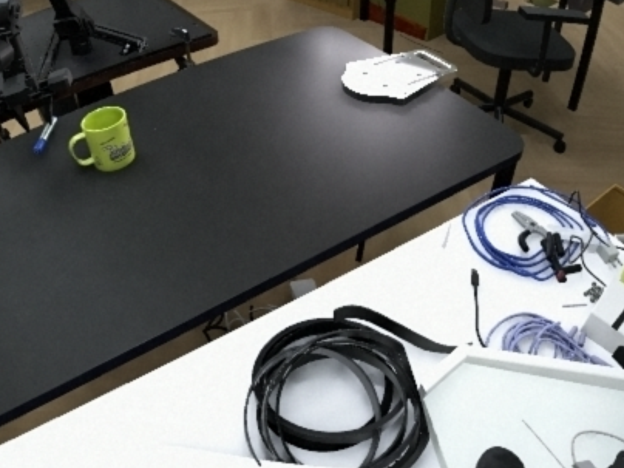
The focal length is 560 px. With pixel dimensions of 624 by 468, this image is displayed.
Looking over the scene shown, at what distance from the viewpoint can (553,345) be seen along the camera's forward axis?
76.7cm

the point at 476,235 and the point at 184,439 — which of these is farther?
the point at 476,235

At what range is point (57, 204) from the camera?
0.956m

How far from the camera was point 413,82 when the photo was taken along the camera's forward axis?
1.214 meters

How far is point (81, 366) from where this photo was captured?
71.0 cm

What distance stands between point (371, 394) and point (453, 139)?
1.945 ft

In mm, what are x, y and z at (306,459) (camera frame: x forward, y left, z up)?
(647, 3, -273)

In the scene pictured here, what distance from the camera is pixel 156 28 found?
4.585 ft

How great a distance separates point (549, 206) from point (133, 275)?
0.734 meters

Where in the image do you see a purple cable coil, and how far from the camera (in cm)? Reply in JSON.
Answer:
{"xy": [556, 329], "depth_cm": 77.4}

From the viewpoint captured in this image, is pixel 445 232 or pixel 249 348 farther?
pixel 445 232

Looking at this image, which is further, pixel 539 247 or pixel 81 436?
pixel 539 247

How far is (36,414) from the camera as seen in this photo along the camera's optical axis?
1428 mm

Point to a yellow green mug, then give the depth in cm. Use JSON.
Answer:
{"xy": [104, 138], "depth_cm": 96.6}

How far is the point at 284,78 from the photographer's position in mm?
1260

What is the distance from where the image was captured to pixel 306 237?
88.8cm

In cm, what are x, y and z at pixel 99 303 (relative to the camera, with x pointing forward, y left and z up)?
(79.1, 31.4, -10.1)

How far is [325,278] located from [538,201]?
0.922 m

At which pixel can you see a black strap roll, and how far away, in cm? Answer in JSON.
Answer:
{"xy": [267, 380], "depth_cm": 69.9}

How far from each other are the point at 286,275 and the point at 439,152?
41.3cm
